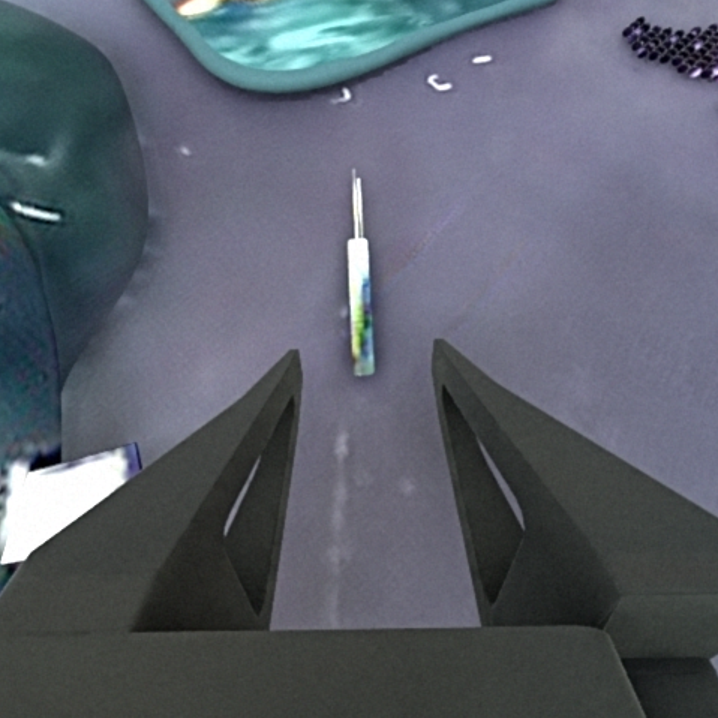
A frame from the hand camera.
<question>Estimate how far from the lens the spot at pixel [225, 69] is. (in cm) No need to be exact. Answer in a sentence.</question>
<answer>From where the picture was taken, the spot at pixel [225, 69] is about 16 centimetres away.</answer>
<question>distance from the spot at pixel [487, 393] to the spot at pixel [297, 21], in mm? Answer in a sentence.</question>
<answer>In the real scene, the spot at pixel [487, 393] and the spot at pixel [297, 21] are separated by 248 millimetres, point to point.</answer>
